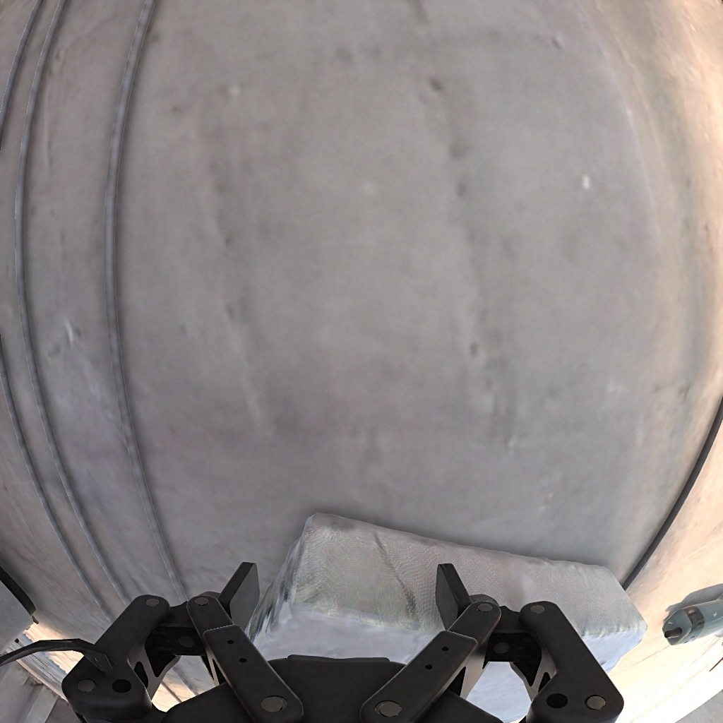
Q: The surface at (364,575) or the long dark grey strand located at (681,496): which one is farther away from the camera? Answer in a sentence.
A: Between the surface at (364,575) and the long dark grey strand located at (681,496), the object deeper in the scene is the long dark grey strand located at (681,496).
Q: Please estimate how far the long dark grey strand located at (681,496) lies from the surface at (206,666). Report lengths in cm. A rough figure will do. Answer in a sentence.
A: Between the long dark grey strand located at (681,496) and the surface at (206,666), the distance is 32 cm.
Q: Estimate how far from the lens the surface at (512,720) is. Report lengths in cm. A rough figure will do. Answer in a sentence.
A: From the lens, the surface at (512,720) is about 18 cm away.
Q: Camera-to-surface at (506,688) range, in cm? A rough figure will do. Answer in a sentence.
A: Judging by eye, the surface at (506,688) is 15 cm from the camera.
